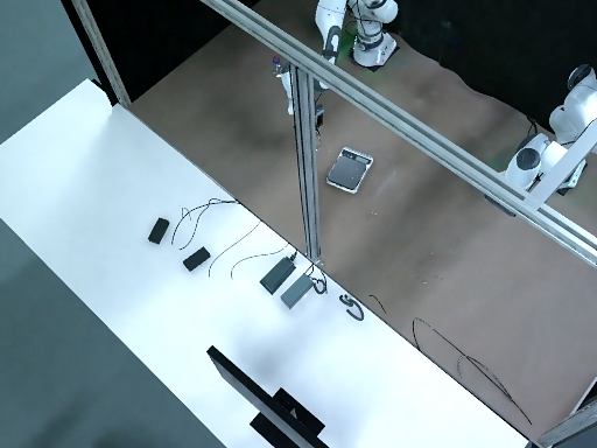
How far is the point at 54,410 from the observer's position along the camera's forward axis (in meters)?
3.195

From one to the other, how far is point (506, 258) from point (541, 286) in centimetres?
17.3

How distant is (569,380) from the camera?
243.0cm

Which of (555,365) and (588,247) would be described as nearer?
(588,247)

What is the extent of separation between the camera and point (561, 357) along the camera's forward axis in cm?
247.1

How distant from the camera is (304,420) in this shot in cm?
240.0

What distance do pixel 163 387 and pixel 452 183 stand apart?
1705mm

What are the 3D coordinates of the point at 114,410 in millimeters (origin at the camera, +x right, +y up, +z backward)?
(-897, -908, -3180)

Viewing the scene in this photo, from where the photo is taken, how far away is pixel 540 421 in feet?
7.770

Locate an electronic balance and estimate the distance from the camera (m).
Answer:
(352, 163), 2.873 m

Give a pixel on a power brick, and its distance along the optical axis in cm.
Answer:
(161, 223), 278.7 cm

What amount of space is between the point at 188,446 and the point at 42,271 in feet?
4.149

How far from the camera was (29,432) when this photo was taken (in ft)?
10.341

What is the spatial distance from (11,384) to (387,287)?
6.512 feet

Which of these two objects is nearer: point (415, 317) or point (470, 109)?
point (415, 317)

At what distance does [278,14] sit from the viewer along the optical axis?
334.7 centimetres

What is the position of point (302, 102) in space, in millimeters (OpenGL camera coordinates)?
(11, 328, -1756)

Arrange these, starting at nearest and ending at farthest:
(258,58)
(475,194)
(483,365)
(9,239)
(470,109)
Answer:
(483,365), (475,194), (470,109), (258,58), (9,239)

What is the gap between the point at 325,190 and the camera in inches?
112.43
